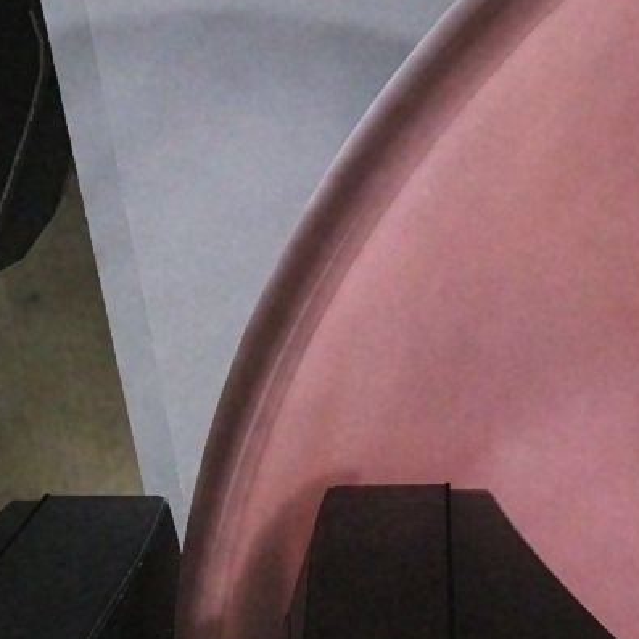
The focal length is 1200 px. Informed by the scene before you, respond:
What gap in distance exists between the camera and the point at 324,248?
63 millimetres

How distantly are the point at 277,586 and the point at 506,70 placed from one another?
4.2 centimetres

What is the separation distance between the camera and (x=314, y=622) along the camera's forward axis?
2.60 inches

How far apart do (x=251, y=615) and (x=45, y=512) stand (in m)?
0.017

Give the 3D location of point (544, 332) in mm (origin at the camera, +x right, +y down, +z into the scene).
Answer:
(22, 1, 116)

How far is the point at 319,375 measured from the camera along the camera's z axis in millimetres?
88

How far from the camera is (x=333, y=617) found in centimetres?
6.6

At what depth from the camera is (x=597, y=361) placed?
120mm

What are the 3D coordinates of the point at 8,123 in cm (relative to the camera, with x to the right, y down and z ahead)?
(-18.8, -11.9, 74.2)

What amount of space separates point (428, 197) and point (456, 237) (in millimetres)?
11

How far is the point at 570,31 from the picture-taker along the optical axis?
8.9 cm

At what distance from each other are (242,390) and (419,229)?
0.033 m

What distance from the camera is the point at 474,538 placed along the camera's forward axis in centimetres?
7.9

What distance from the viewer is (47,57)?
2.491 ft

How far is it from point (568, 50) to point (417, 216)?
17 mm

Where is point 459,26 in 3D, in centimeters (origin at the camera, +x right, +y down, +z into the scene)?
(0.7, -1.5, 6.1)

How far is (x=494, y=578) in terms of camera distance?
0.072m

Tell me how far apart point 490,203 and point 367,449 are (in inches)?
0.94
